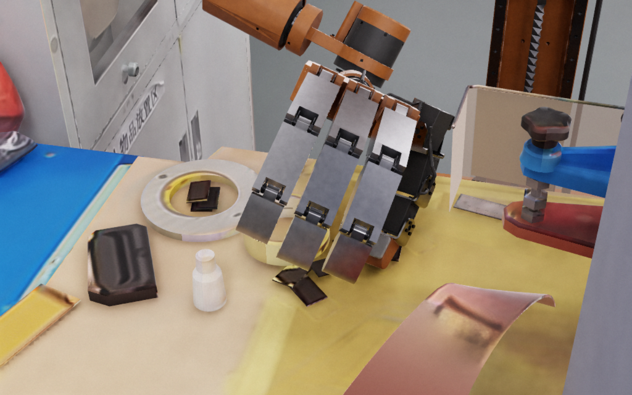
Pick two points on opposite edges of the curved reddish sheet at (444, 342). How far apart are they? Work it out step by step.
Actual size ≈ 6.2 cm
Edge pixels: (412, 311), (478, 375)
Size in pixels = √((478 - 412)² + (375 - 311)²) = 92 px
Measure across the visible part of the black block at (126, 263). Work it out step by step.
Actual size ≈ 6.3 cm
Edge pixels: (87, 270), (152, 260)
Size in pixels = √((152 - 87)² + (270 - 260)²) = 66 px
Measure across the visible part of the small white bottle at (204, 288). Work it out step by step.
Actual size ≈ 3.0 cm
Edge pixels: (193, 290), (224, 287)
Size in pixels = √((224 - 193)² + (290 - 287)²) = 31 px
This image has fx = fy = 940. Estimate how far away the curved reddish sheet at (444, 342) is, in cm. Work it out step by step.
Depth = focal length × actual size / size in pixels = 940 × 6.2 / 92 = 63.3 cm
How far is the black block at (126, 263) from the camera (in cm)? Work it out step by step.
Depth = focal length × actual size / size in pixels = 940 × 6.3 / 66 = 89.7 cm
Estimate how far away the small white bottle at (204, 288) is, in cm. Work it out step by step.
Depth = focal length × actual size / size in pixels = 940 × 3.0 / 31 = 91.0 cm
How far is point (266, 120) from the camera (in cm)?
263.0
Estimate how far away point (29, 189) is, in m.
1.074
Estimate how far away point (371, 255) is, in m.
0.929
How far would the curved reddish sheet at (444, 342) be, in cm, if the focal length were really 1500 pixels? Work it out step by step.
Depth = focal length × actual size / size in pixels = 1500 × 6.2 / 92 = 101.1 cm
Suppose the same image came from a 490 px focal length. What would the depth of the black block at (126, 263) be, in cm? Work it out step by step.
Depth = focal length × actual size / size in pixels = 490 × 6.3 / 66 = 46.8 cm
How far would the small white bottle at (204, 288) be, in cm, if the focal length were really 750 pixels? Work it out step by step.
Depth = focal length × actual size / size in pixels = 750 × 3.0 / 31 = 72.6 cm
